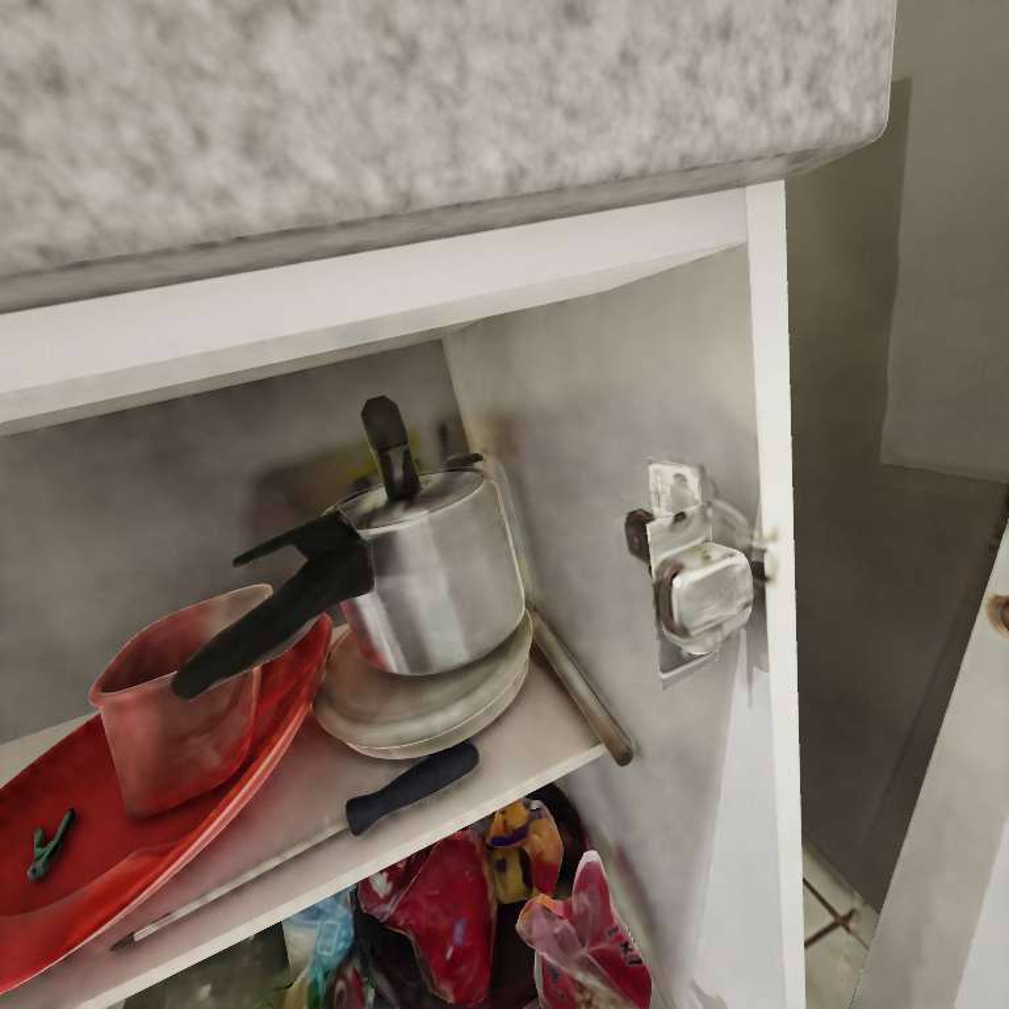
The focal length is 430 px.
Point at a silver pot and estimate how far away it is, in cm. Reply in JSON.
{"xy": [397, 614], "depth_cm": 37.5}
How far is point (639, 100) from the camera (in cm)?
7.8
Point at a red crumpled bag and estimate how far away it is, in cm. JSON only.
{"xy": [448, 946], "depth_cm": 48.5}
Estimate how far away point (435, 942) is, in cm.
49.4
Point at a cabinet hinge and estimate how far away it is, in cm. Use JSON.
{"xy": [682, 543], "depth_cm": 13.0}
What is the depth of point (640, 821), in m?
0.371
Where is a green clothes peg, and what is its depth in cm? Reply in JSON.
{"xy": [49, 852], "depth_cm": 35.7}
